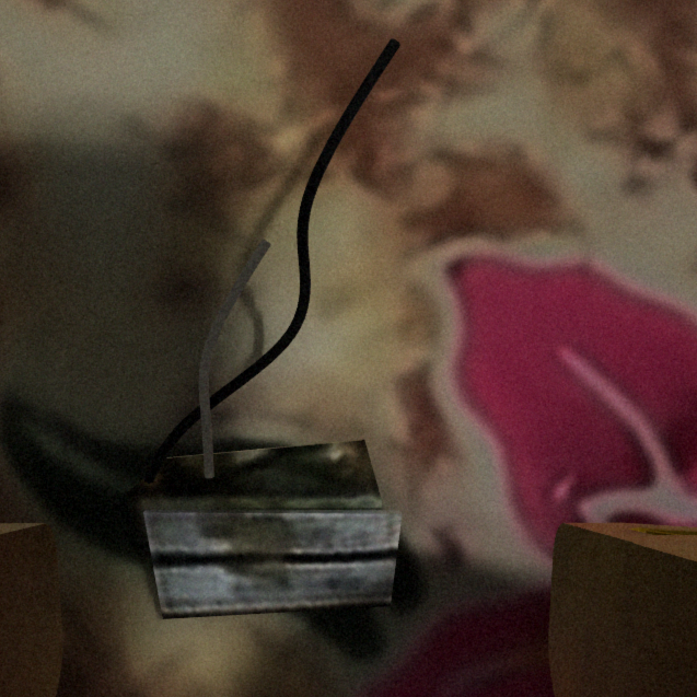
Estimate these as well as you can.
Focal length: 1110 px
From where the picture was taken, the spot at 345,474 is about 4.6 inches away.
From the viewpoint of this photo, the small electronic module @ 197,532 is 4.7 inches away.
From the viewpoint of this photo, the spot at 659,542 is 3.0 inches away.
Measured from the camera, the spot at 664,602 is 2.7 inches away.
